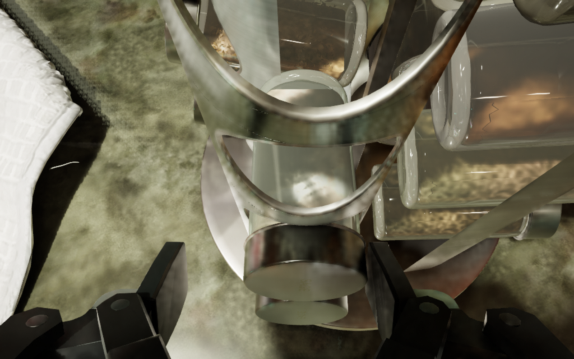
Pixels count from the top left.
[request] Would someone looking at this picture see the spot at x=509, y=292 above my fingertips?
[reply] No.
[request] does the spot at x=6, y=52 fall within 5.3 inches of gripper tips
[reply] no
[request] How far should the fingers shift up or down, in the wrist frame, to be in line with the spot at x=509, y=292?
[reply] Go 2.8 inches down.
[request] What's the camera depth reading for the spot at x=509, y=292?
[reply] It's 10.5 inches away.
